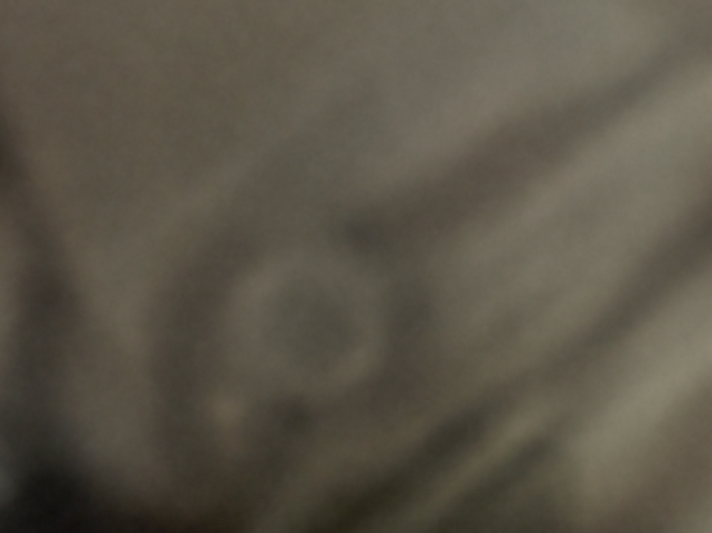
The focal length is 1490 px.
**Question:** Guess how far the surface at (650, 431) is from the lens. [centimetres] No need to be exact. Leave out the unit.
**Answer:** 11

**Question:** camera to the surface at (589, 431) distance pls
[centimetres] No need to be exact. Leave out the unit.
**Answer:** 11

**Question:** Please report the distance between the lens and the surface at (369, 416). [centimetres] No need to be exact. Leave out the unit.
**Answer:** 11

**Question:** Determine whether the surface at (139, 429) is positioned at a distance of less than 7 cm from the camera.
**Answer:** no

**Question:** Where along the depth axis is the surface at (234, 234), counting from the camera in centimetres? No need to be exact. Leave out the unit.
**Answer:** 10

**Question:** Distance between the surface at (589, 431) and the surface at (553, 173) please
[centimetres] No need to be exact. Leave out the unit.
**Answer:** 2

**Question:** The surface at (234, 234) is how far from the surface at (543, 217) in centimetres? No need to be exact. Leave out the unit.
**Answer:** 2

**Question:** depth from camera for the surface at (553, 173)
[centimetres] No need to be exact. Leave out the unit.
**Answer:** 10

